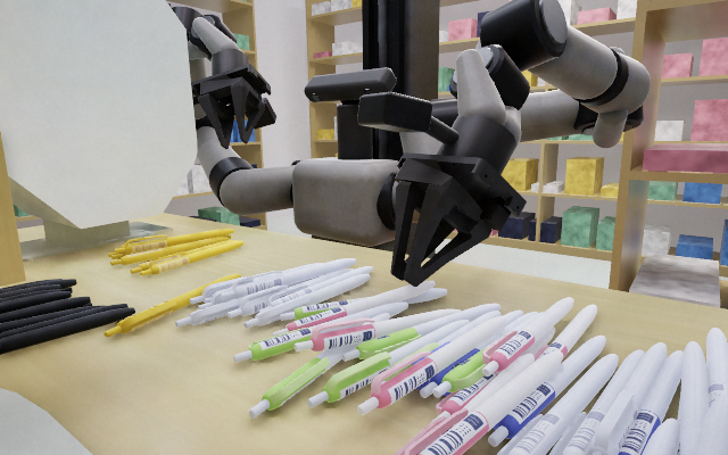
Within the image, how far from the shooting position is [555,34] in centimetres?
41.3

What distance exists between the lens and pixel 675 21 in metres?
1.103

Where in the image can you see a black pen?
(63, 282)

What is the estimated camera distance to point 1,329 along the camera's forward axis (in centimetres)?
33.0

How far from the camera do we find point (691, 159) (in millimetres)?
1035

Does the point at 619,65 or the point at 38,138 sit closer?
the point at 38,138

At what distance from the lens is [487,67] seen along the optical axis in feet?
1.330

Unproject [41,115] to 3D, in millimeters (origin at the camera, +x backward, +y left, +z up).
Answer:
(-483, 332, 115)

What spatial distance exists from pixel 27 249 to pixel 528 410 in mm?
613

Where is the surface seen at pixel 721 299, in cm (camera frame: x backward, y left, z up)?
(-126.0, -96.0, -19.4)

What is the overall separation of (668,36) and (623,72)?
102.8cm

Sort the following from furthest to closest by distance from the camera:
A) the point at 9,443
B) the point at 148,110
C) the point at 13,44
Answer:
the point at 148,110 > the point at 13,44 > the point at 9,443

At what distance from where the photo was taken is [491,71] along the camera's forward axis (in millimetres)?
402

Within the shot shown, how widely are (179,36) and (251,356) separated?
468 mm

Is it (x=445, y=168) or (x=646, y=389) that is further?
(x=445, y=168)

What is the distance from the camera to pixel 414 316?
1.100 feet

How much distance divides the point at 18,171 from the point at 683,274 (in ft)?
4.771

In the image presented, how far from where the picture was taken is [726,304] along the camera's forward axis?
48.34 inches
